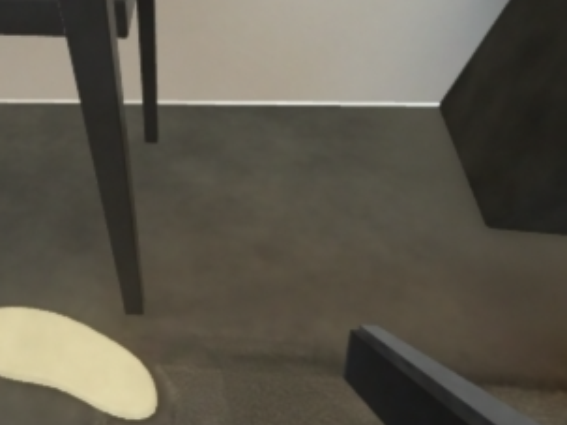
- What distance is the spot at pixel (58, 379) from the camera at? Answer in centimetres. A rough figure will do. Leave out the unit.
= 36
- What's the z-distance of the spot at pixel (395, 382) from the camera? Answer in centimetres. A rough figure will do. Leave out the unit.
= 7
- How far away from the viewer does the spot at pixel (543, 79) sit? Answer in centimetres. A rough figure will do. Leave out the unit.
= 83
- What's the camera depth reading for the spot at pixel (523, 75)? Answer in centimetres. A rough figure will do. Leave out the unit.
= 88
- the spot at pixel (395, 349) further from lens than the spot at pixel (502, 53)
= no
